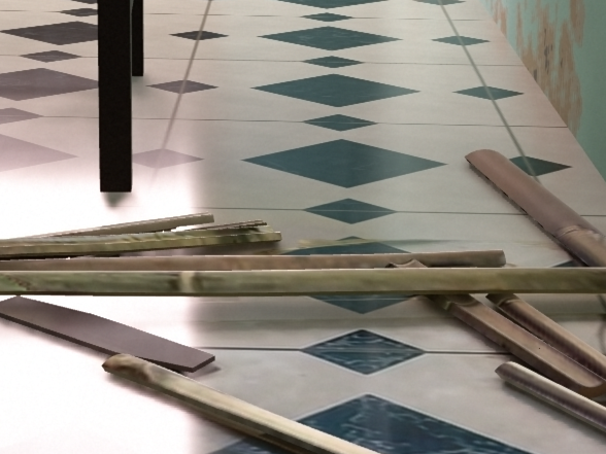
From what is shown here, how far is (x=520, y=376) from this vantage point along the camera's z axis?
91.1cm

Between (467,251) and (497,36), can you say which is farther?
(497,36)

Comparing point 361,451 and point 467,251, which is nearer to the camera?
point 361,451

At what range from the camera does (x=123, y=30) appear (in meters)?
1.260

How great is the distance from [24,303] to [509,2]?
1.085 meters

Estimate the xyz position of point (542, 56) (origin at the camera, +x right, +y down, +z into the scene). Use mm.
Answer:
(239, -171, 1712)

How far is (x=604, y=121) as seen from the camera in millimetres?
1369

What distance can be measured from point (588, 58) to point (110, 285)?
589mm

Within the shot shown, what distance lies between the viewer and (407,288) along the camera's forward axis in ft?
3.376

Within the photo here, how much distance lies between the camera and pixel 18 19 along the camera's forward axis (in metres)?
2.065

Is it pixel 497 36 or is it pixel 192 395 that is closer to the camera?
pixel 192 395

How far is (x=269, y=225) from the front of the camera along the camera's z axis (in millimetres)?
1181

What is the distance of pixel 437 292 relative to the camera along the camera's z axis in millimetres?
1033

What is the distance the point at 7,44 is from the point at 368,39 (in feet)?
1.350

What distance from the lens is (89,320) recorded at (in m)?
0.993

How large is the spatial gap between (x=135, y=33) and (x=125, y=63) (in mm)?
464

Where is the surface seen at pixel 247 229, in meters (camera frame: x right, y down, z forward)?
(-0.038, 0.001, 1.174)
